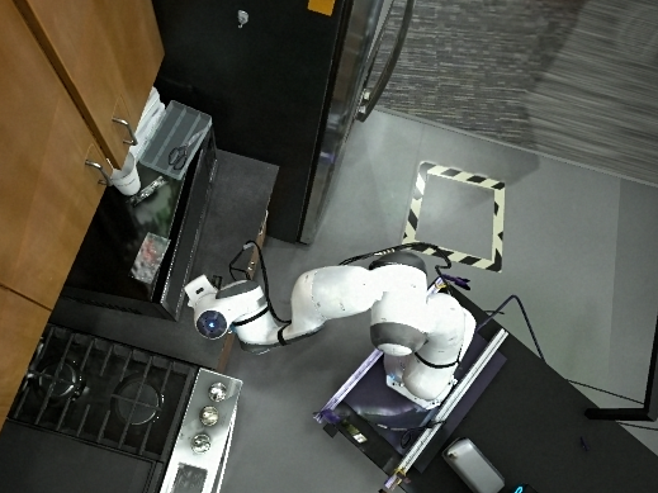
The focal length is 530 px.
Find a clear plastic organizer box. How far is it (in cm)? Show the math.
Position in the image: (179, 121)
Edges: (157, 171), (192, 107)
Span in pixels = sqrt((192 - 157)^2 + (171 - 107)^2) = 73 px
True span: about 21.0 cm
Depth = focal length * true span / span in pixels = 530 * 21.0 / 73 = 152.5 cm
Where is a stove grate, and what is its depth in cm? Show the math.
Position in the image: (152, 361)
Edges: (29, 370), (179, 414)
Span in pixels = sqrt((179 - 29)^2 + (414 - 370)^2) = 156 px
True span: about 43.0 cm
Depth = focal length * true span / span in pixels = 530 * 43.0 / 156 = 146.1 cm
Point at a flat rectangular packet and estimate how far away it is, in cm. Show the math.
Position in the image: (154, 246)
Edges: (139, 280), (159, 235)
Span in pixels = sqrt((159 - 139)^2 + (280 - 235)^2) = 49 px
True span: about 12.4 cm
Depth = focal length * true span / span in pixels = 530 * 12.4 / 49 = 134.1 cm
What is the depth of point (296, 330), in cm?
118.2
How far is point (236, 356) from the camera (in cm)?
243.1
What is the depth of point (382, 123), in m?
2.881
